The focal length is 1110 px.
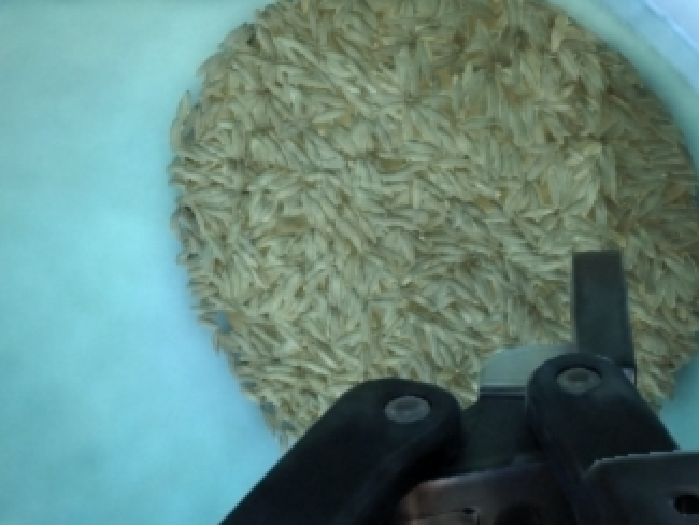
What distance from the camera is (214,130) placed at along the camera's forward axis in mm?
218

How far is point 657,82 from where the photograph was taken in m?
0.179

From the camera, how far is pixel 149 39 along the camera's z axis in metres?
0.198

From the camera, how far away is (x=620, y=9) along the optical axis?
0.128 meters

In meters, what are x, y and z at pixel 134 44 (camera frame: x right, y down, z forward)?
(-0.037, -0.038, 0.197)

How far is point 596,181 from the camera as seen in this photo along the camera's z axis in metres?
0.190

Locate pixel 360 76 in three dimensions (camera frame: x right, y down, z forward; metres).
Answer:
(0.002, -0.033, 0.199)

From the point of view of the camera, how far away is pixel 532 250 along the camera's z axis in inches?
7.95

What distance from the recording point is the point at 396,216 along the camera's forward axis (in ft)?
0.700

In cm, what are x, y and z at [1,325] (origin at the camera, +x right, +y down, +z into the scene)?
(-6.0, 1.0, 21.0)

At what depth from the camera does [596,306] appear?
0.474ft

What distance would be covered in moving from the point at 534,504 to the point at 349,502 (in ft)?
0.084

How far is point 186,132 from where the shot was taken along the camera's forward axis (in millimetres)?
220
